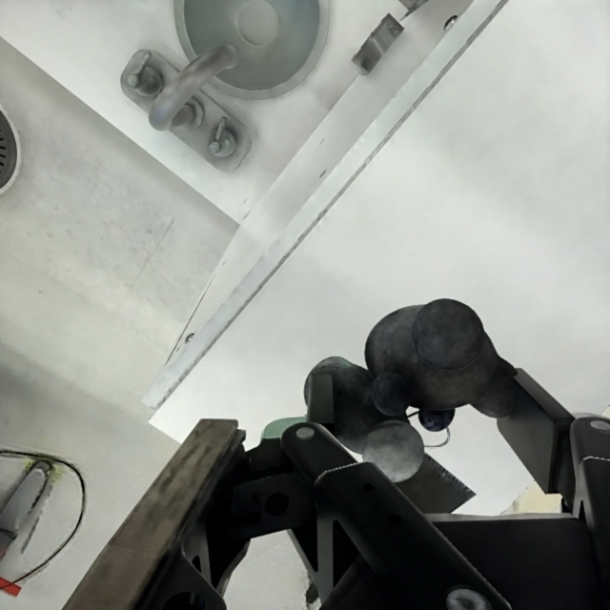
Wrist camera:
the grey tap nozzle along-axis offset from the fingertips:
29.0 cm.
the grey tap nozzle left/right of gripper:
Left.
vertical fingertip jog to the grey tap nozzle in wrist frame:
13.6 cm up.
